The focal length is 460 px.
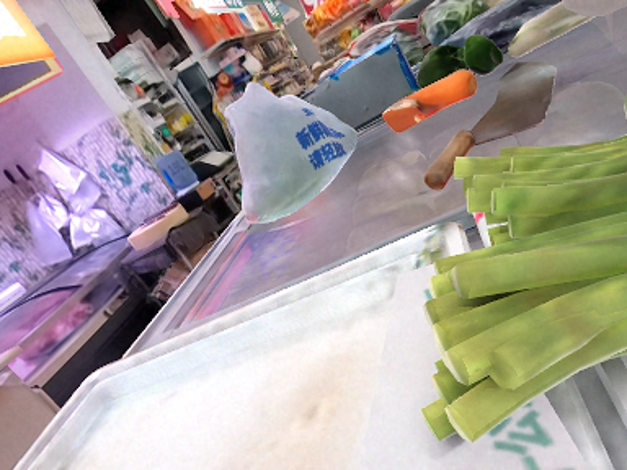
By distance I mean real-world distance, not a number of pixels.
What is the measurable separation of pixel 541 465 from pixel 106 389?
1.556 feet

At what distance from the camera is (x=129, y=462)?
384 millimetres

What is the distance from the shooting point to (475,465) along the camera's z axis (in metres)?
0.179

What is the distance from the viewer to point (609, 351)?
179mm

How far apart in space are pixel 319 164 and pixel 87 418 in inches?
20.48

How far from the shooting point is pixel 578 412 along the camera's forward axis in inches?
7.07

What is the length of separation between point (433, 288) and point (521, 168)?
0.330ft

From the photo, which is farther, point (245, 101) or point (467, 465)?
point (245, 101)

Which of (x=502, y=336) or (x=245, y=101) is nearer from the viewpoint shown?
(x=502, y=336)

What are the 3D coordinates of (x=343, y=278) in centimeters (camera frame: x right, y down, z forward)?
(2.8, 3.9, 41.5)

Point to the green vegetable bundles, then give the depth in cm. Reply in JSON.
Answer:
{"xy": [503, 340], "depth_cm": 17.1}

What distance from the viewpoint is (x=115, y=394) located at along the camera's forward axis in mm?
507

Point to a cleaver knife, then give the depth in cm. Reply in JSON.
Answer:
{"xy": [524, 113], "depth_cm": 60.5}

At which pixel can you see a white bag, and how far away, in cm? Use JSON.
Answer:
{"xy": [294, 154], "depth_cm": 79.6}

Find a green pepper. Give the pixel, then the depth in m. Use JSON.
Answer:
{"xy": [475, 44], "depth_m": 0.898}

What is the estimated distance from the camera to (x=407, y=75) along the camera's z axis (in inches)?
45.56

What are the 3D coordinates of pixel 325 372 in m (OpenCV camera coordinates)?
(0.009, 0.104, 0.345)

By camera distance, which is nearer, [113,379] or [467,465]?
[467,465]

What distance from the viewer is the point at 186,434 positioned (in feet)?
1.226

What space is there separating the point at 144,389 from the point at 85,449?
2.96 inches

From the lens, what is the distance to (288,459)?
0.287 meters

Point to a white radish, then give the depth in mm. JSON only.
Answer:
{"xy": [562, 23], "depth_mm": 850}

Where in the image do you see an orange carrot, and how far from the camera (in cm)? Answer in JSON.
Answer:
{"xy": [409, 108], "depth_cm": 86.5}
